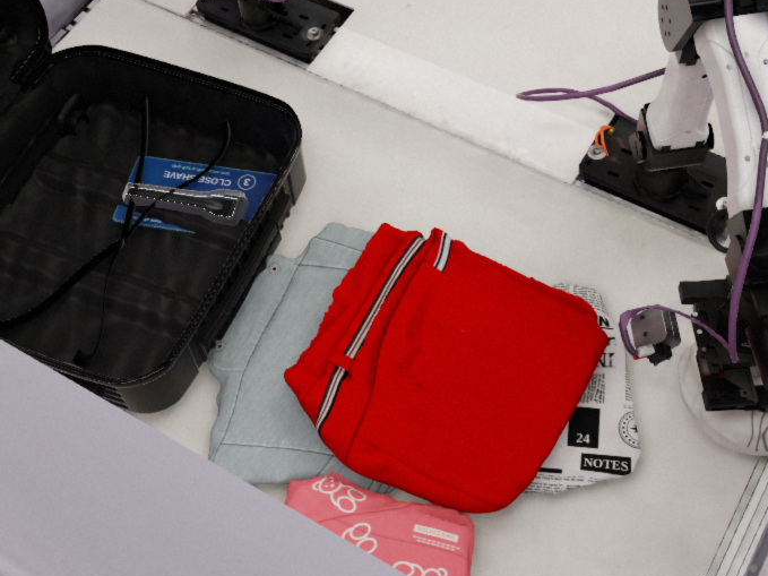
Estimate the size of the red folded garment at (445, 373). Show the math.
Real span ≈ 29.9 cm
Edge pixels: (324, 313), (561, 431)
Apparent span = √((561 - 324)² + (431 - 313)²) = 265 px
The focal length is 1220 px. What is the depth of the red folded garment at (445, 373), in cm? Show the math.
Distance = focal length · real span / apparent span = 1220 · 29.9 / 265 = 137.7 cm
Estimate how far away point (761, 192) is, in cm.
107.3
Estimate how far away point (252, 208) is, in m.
1.55
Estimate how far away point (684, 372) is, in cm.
134.6
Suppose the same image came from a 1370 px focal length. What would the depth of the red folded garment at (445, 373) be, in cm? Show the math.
Distance = focal length · real span / apparent span = 1370 · 29.9 / 265 = 154.6 cm
